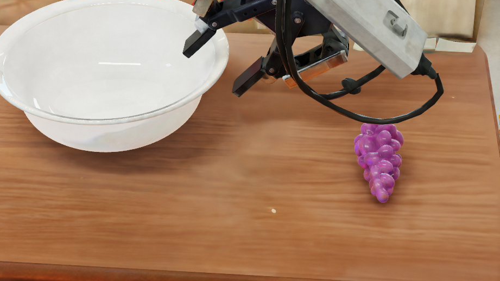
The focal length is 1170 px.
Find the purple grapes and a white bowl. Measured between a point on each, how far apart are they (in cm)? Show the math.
Purple grapes: at (387, 139), depth ≈ 95.6 cm
White bowl: at (82, 94), depth ≈ 107.5 cm
Offset across the image ≈ 26.6 cm
Depth offset = 107.5 − 95.6 = 11.9 cm
Distance = √(offset across the image² + depth offset²) = √(26.6² + 11.9²) = 29.1 cm
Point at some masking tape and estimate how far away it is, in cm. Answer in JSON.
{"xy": [444, 44], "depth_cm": 113.4}
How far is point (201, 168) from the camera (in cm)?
99.2
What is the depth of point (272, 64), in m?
0.983
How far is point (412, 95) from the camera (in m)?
1.072
